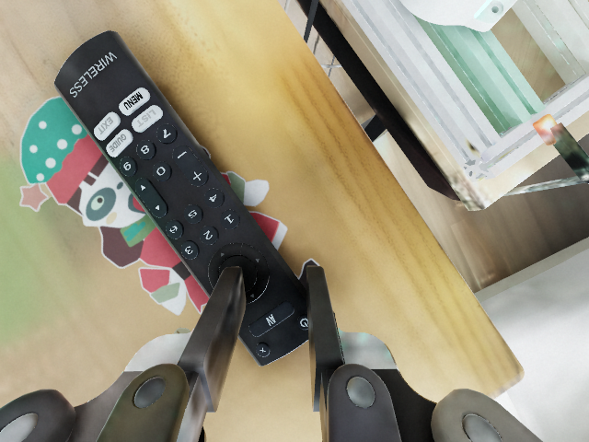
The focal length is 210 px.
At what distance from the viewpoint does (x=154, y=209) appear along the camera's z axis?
0.299ft

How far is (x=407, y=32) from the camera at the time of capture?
0.291 meters

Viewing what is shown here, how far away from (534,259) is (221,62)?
1.601 m

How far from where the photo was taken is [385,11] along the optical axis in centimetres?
28.2

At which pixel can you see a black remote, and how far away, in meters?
[179,209], 0.091 meters

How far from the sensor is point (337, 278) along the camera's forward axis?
10.7 centimetres

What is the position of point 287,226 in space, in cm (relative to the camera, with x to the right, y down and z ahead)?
(-0.3, 0.3, 10.7)

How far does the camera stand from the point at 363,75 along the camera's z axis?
36.9cm

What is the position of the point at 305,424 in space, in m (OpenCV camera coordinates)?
(0.005, 0.101, 0.107)

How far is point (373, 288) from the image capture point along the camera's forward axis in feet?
0.352

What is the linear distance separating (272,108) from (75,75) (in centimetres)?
8.4

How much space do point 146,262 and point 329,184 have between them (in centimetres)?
9.9

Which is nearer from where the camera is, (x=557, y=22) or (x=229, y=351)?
(x=229, y=351)

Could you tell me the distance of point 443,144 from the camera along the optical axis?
32.0 centimetres

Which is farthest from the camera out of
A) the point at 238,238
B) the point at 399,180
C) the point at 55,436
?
the point at 399,180

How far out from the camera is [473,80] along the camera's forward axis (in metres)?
0.306

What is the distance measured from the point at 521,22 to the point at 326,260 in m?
0.505

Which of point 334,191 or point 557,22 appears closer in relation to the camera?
point 334,191
